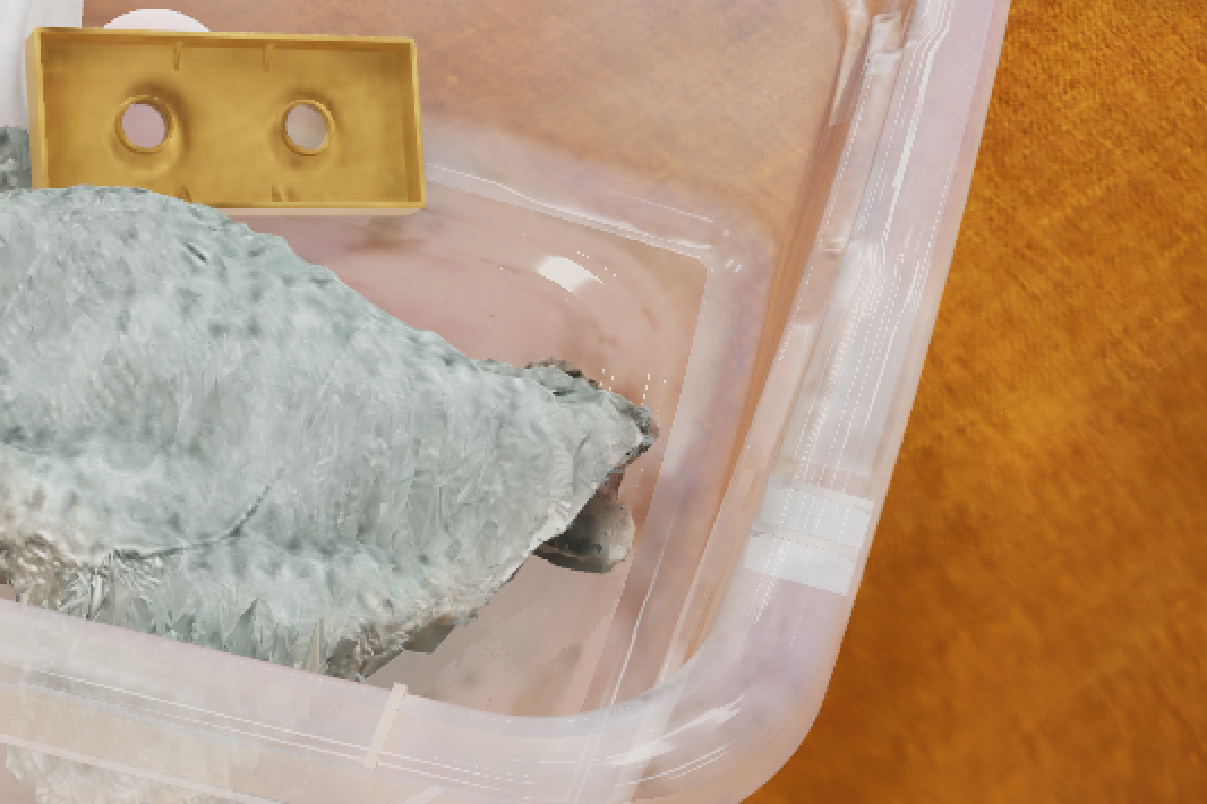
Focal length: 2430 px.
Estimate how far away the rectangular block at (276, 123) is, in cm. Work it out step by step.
True size: about 9.0 cm
Edge pixels: (27, 117), (420, 128)
Apparent size = sqrt((420 - 27)^2 + (128 - 117)^2) = 393 px
Depth = focal length * true size / apparent size = 2430 * 9.0 / 393 = 55.6 cm
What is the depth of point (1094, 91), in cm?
60.4
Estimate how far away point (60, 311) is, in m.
0.47
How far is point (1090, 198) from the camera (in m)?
0.58
